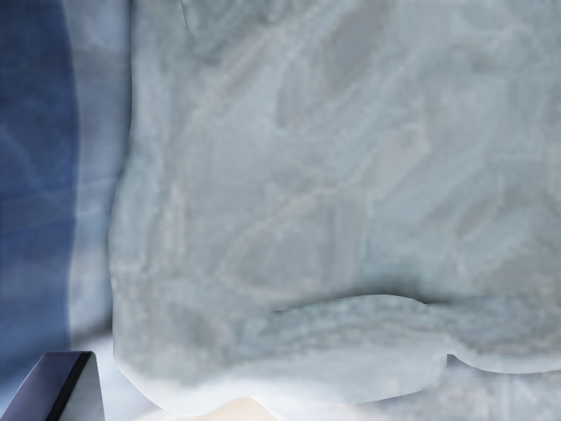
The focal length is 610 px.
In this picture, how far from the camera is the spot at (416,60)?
Estimated at 8.1 cm.
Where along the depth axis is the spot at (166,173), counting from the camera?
Estimated at 9.4 cm.
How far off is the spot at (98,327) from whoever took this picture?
Approximately 13.1 cm.
